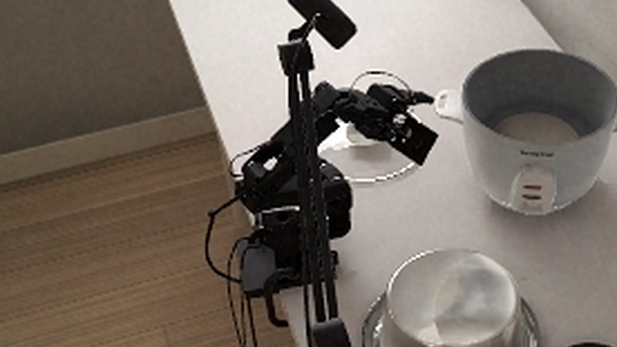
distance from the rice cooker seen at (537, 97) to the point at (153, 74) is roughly 4.5 feet
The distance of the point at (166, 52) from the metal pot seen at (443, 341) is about 5.3 feet.
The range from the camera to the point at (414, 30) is 5.9 feet.
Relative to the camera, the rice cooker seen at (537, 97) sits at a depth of 4.9 feet.
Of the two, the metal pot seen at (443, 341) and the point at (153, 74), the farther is the point at (153, 74).
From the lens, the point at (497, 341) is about 3.8 feet away.
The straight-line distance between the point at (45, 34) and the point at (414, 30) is 3.5 feet.
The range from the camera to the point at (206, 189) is 8.6 feet.
